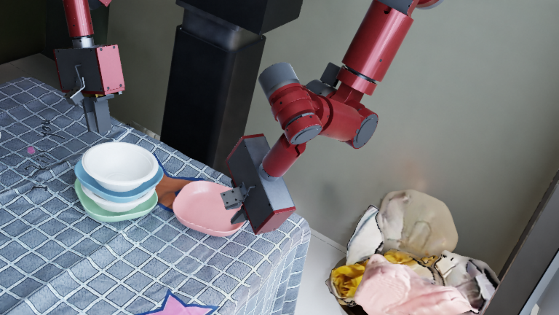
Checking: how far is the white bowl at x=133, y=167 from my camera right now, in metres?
Roughly 1.22 m from the viewpoint.
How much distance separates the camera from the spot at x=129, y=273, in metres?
Roughly 1.08 m from the viewpoint.
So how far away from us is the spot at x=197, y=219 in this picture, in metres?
I'd say 1.23 m.
